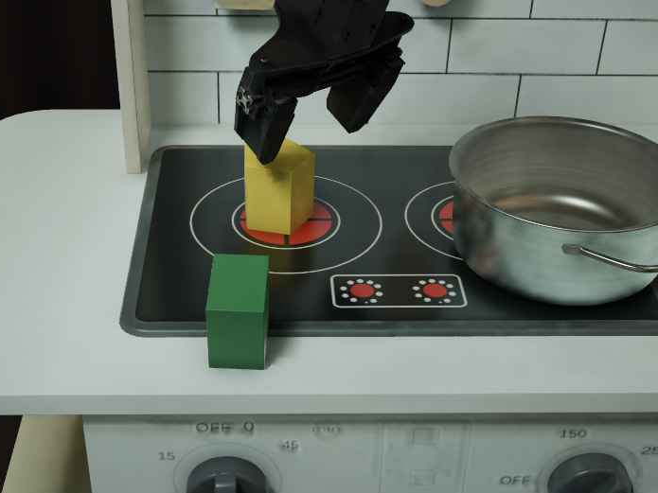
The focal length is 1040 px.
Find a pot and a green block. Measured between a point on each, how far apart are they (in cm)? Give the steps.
Pot: at (575, 181), depth ≈ 58.7 cm
Green block: at (240, 306), depth ≈ 45.5 cm
Offset in the image plane ≈ 19.4 cm
Depth offset = 58.7 - 45.5 = 13.2 cm
Straight-line distance = √(offset in the image plane² + depth offset²) = √(19.4² + 13.2²) = 23.5 cm
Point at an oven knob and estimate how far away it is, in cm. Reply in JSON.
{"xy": [595, 485], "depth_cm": 49.6}
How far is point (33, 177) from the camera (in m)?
0.623
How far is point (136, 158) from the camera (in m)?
0.622
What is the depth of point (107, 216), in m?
0.588
